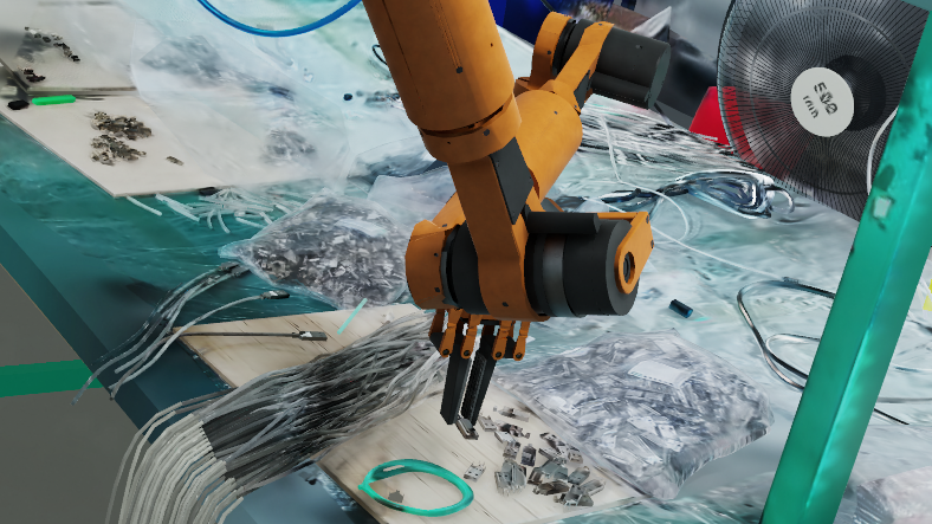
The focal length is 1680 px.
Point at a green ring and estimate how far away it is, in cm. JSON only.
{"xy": [426, 466], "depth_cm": 145.7}
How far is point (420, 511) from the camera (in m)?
1.39
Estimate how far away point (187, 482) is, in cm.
138.7
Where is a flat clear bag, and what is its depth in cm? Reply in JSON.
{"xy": [265, 150], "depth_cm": 209.2}
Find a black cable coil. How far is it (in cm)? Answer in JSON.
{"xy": [684, 185], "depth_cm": 236.0}
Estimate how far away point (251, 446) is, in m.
1.41
